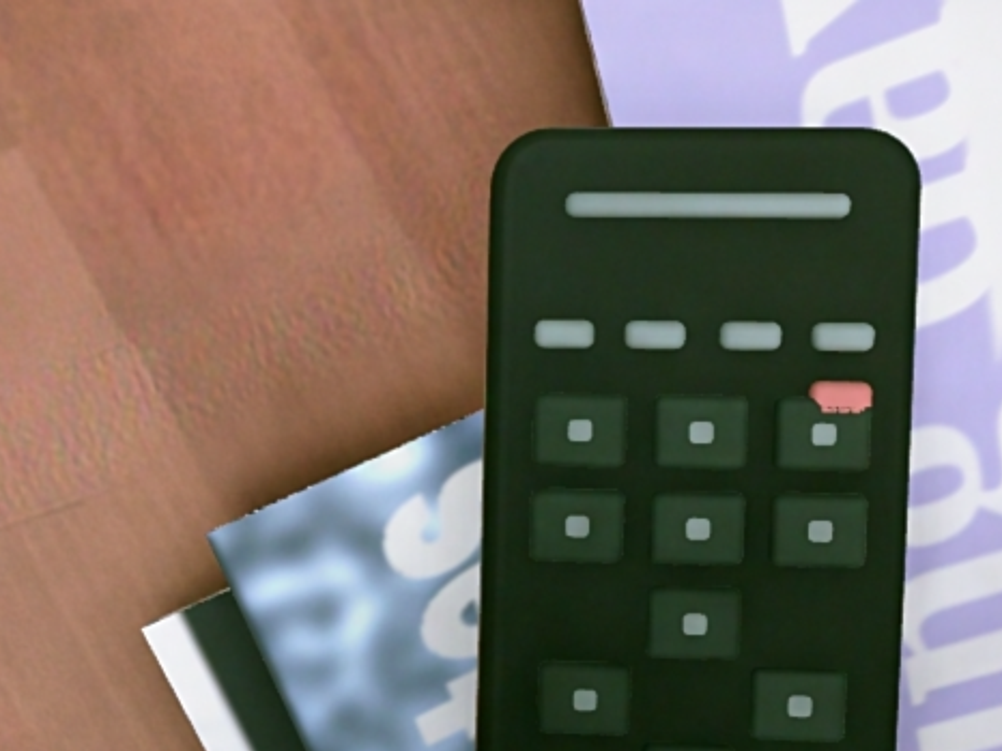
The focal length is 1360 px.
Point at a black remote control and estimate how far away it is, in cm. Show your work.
Pixel: (663, 612)
Opposite edges: (481, 523), (907, 534)
Apparent size = sqrt((907 - 481)**2 + (534 - 523)**2) = 426 px
Physical size ~ 4.3 cm
Depth = focal length * physical size / apparent size = 1360 * 4.3 / 426 = 13.7 cm
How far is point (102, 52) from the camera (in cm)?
20.1
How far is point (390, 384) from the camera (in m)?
0.202
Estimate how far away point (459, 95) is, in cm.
19.8
